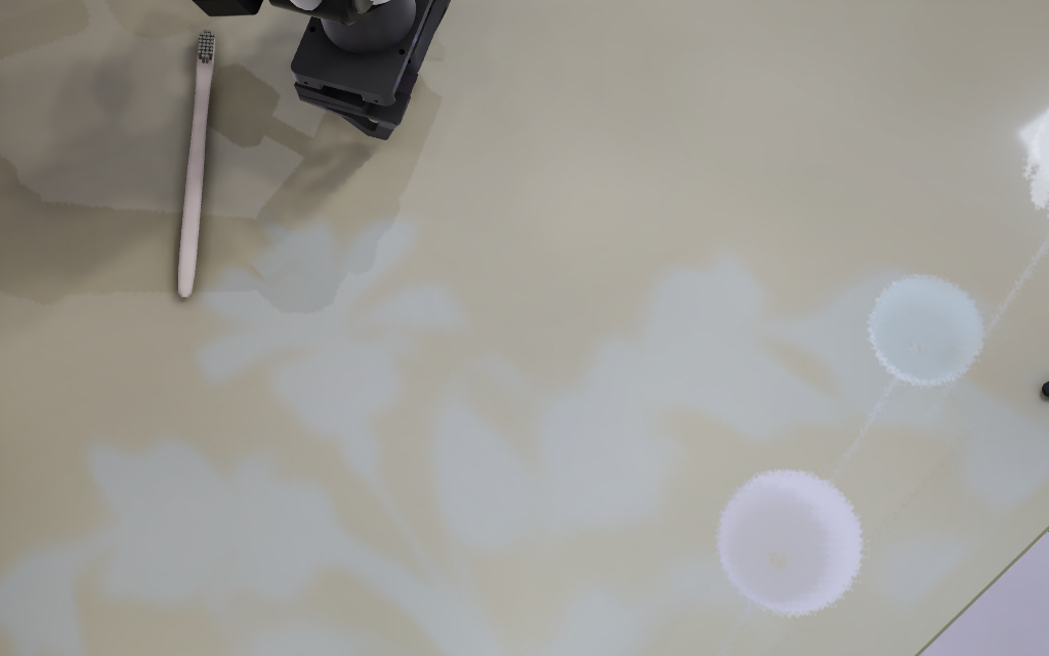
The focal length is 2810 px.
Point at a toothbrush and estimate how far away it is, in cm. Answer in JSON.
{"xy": [199, 127], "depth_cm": 175.1}
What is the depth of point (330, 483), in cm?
168.8
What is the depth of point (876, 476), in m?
1.717
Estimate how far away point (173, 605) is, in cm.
165.5
